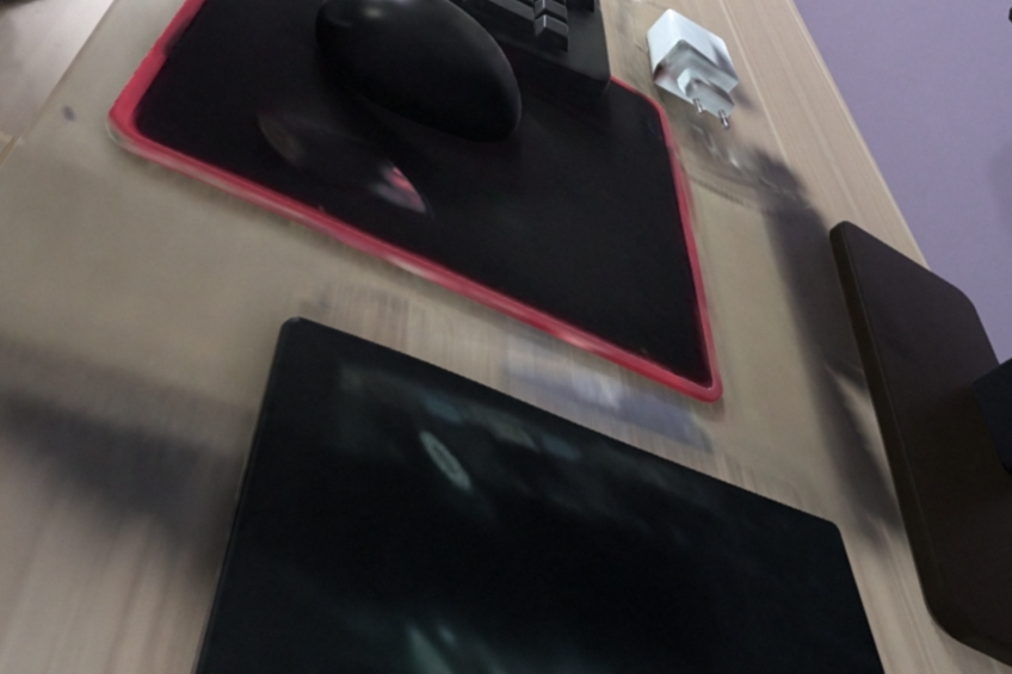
Input: how long is the black computer mouse at <397, 47>
Answer in a sentence.
Output: Lengthwise, the black computer mouse at <397, 47> comes in at around 3.6 inches.
Input: How wide do my fingers need to spread to hold the black computer mouse at <397, 47>? Answer in a sentence.
Output: Side to side, the width of the black computer mouse at <397, 47> is about 2.1 inches.
Input: need distance the black computer mouse at <397, 47> to the white charger plug at <702, 78>
Answer in a sentence.
Output: A straight line from the black computer mouse at <397, 47> to the white charger plug at <702, 78> would be 9.0 inches long.
Input: Can you tell how far the black computer mouse at <397, 47> is from the camera? Answer in a sentence.
Output: The black computer mouse at <397, 47> appears at a camera distance of 12.1 inches.
